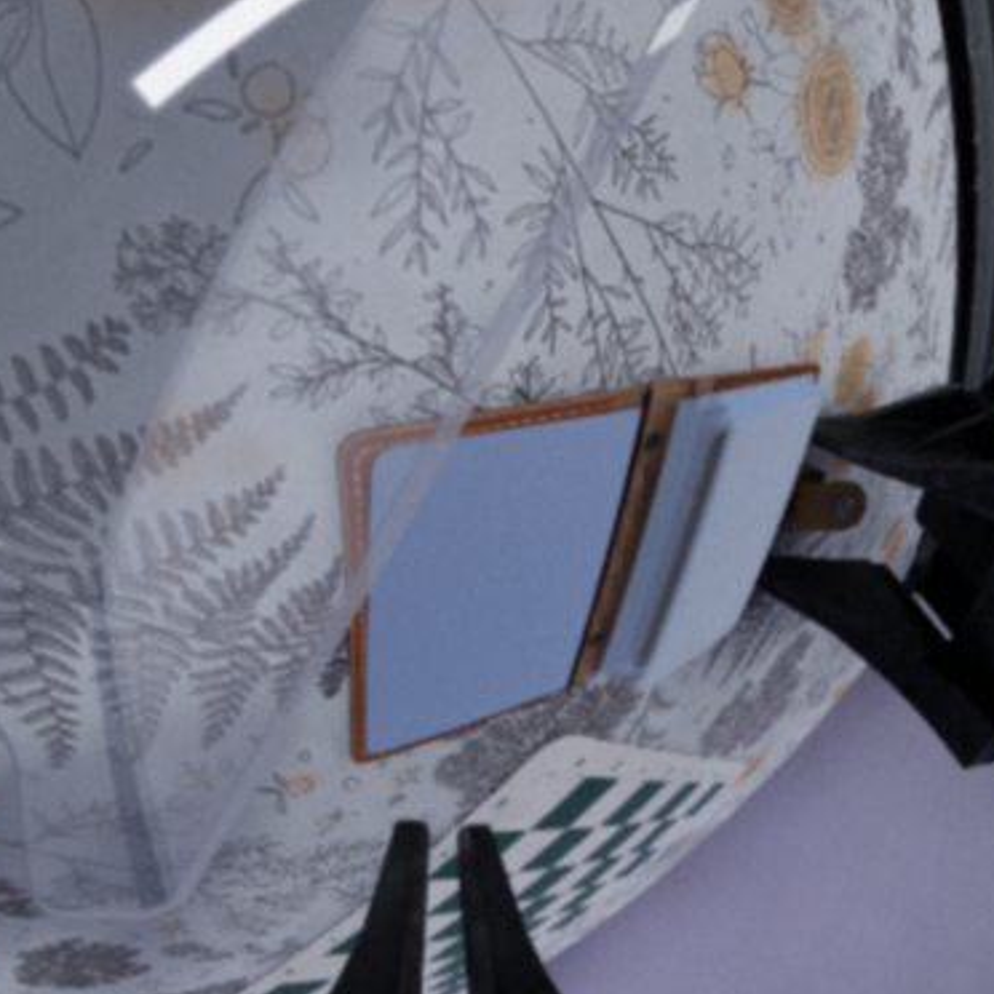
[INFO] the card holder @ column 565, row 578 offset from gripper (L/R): 3.2 centimetres to the right.
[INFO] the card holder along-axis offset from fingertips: 7.1 centimetres.
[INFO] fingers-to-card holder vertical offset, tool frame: 2.2 centimetres up.
